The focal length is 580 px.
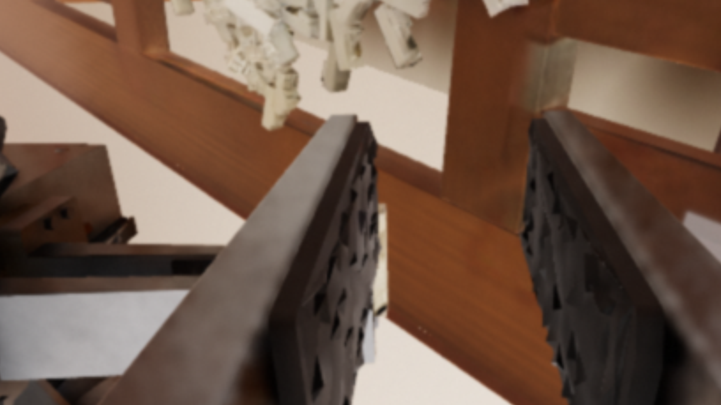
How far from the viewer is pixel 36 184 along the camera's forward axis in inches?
7.50

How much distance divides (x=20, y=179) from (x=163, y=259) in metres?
0.06

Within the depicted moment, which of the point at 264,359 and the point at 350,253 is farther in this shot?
the point at 350,253

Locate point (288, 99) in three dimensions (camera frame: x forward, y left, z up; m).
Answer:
(0.344, 0.039, 0.058)

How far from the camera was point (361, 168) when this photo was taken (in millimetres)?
72

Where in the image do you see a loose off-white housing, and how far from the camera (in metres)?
(394,38), 0.265 metres

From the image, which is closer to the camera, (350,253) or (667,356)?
(667,356)

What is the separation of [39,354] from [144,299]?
0.03 meters

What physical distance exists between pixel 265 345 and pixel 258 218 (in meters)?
0.02

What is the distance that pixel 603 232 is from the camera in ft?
0.16

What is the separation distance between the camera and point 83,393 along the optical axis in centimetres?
40.9

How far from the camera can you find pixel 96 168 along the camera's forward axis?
22.3 centimetres

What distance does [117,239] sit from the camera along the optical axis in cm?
22.7

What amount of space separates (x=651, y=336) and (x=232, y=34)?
1.193 ft

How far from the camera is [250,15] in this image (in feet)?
1.05

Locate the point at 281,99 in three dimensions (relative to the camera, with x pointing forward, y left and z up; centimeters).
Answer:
(34.8, 4.3, 5.8)

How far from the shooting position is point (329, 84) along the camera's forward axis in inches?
12.23
